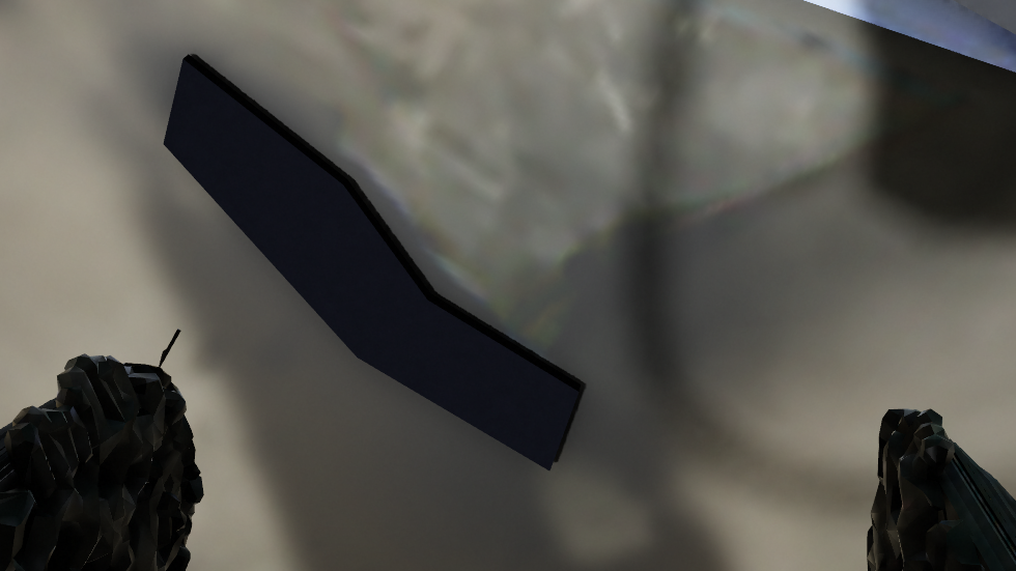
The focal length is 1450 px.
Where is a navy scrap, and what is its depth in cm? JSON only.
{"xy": [249, 159], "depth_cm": 27.6}
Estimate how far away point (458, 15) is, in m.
0.266
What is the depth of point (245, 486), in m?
0.307
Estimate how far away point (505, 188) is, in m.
0.277
